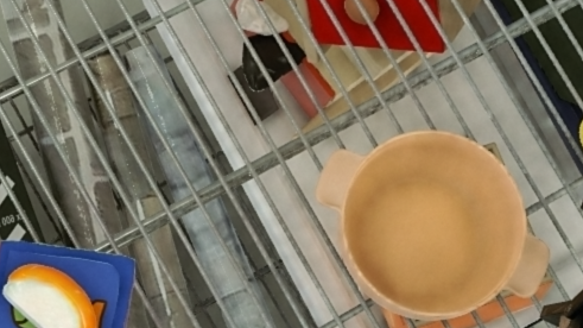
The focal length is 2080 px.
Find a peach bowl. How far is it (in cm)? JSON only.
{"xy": [437, 253], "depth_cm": 135.4}
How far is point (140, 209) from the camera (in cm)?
186.0
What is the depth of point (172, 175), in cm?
188.2
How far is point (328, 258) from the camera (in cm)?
177.0
